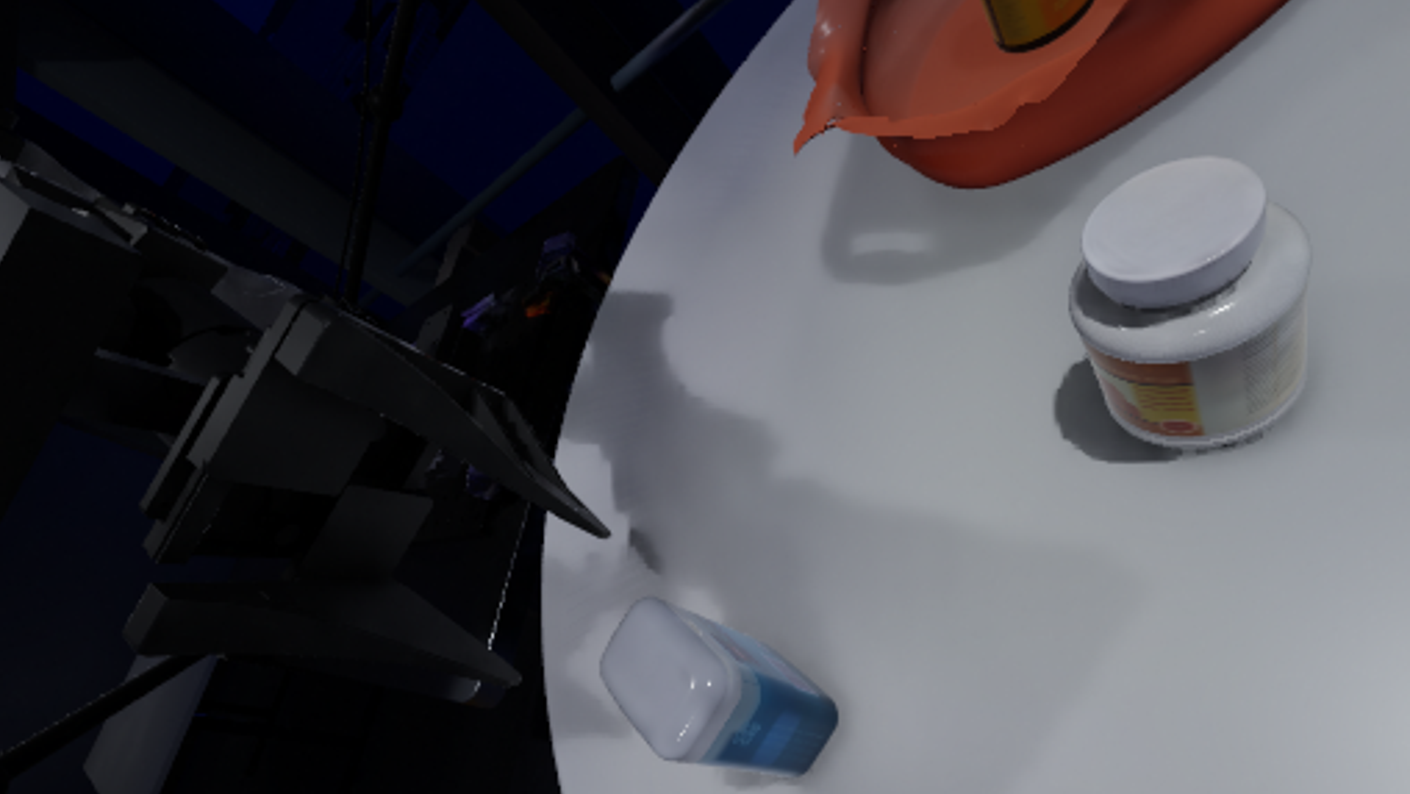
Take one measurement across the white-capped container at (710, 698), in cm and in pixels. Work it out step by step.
Real span ≈ 10.3 cm
Endpoints: (602, 653), (824, 747)
Apparent span = sqrt((824 - 602)^2 + (747 - 653)^2) = 241 px
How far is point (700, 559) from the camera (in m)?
0.36
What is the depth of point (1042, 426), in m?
0.26
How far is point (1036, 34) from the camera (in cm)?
32.8
